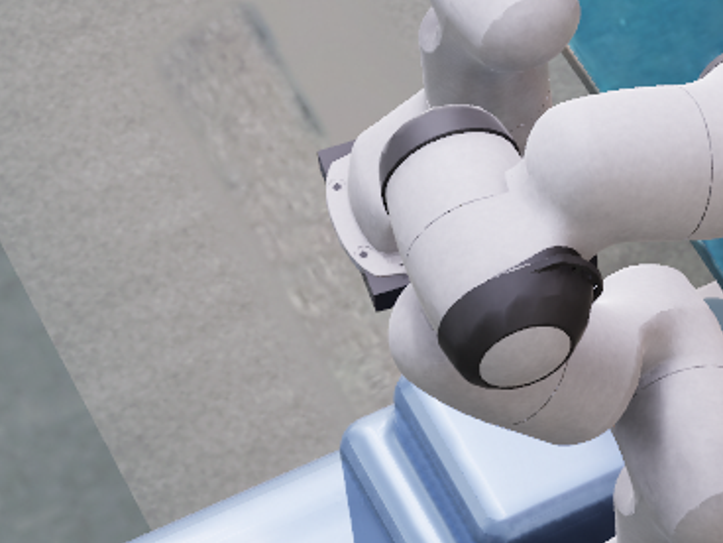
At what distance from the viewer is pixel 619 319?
123.32 inches

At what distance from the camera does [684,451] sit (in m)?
3.153

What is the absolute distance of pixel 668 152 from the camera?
9.550 ft

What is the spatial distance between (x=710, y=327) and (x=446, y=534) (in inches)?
19.64

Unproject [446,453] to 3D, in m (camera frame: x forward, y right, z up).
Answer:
(3.619, 0.074, -0.156)

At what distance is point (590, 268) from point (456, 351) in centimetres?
10.9

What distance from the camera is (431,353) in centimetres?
301.6

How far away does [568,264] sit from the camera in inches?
114.35

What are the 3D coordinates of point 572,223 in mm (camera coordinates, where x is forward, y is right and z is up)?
(2916, 147, 33)

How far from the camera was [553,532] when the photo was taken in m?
3.587

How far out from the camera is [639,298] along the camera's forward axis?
3.206 metres

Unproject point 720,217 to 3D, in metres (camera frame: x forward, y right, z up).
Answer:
(2.945, 0.252, 0.038)

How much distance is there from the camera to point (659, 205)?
291.7 cm

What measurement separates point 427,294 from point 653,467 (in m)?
0.316

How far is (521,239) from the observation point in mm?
2914
